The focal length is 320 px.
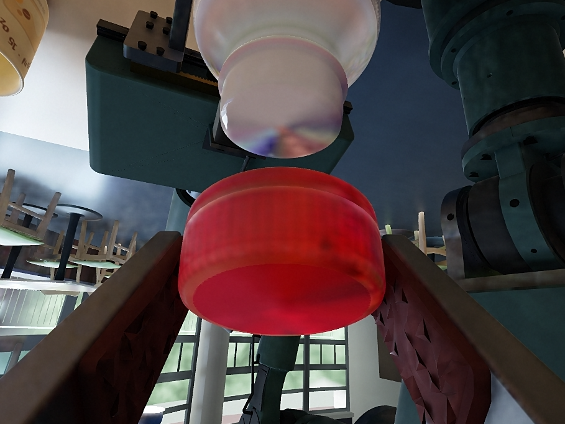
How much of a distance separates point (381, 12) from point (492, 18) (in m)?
0.876

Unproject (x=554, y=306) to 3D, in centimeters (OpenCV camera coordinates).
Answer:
(19.2, 6.7, 23.2)

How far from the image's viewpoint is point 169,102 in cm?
16.6

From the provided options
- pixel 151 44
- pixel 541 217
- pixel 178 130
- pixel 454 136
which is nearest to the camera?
pixel 151 44

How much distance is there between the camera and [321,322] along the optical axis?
68 mm

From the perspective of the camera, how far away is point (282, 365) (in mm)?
502

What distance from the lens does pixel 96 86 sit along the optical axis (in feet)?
0.512

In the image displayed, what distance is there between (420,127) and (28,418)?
187.4cm

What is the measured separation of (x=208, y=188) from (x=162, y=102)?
12.8cm

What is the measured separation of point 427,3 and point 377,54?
2.935 feet

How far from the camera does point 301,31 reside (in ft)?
0.281

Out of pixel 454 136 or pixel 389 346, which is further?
pixel 454 136

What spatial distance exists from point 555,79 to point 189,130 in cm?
36.5

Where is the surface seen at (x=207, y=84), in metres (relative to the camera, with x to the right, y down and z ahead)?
(-0.039, -0.066, 0.164)

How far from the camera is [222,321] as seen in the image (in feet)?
0.222

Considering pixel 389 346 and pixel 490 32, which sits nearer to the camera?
pixel 389 346

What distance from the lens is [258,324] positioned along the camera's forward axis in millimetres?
69

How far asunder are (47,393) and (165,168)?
184 mm

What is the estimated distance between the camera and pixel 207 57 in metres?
0.105

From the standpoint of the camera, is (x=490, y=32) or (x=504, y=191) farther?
(x=490, y=32)

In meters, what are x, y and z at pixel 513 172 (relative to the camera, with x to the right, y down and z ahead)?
(0.222, -0.038, 0.314)

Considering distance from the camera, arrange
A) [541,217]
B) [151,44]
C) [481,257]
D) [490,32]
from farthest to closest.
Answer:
[490,32] → [481,257] → [541,217] → [151,44]

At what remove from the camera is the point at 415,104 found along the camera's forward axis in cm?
152.6
